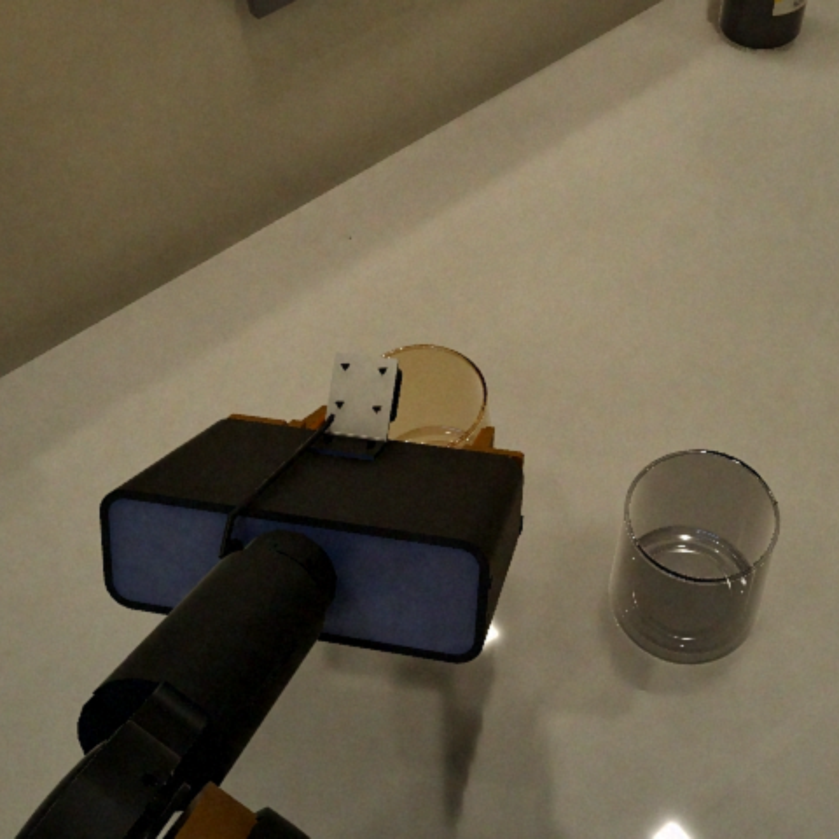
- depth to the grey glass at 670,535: 54.8 cm.
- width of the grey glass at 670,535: 7.0 cm.
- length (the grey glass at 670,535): 10.9 cm.
